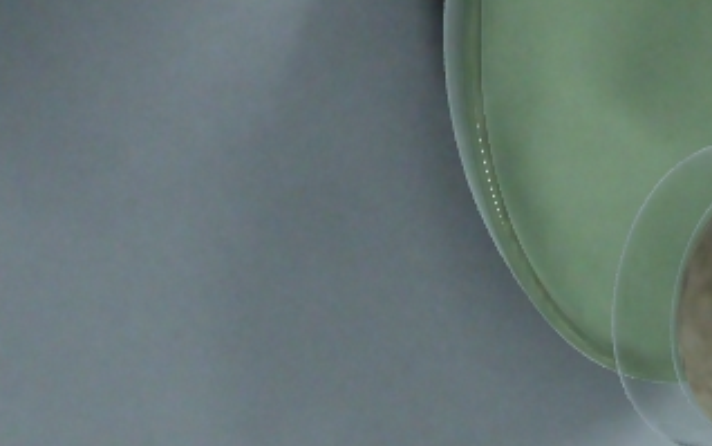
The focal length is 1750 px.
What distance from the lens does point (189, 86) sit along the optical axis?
0.678 feet

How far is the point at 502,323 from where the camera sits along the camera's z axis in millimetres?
249

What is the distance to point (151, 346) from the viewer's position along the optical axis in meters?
0.21

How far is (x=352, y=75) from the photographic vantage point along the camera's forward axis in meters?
0.22

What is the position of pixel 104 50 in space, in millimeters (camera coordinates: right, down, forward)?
(-28, -19, 198)

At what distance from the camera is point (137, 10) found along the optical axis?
200mm

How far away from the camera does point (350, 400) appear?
0.758 ft

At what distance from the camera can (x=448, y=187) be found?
9.39 inches

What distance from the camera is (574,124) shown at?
24.6 centimetres

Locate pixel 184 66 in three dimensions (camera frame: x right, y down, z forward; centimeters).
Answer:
(-2.0, -1.8, 20.6)

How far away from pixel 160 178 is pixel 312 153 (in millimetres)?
24

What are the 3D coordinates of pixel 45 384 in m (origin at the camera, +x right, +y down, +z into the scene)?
(-0.035, 0.018, 0.199)

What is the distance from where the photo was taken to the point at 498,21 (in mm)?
232

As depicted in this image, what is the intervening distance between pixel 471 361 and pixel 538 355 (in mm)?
14

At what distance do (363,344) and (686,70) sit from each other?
6.9 cm
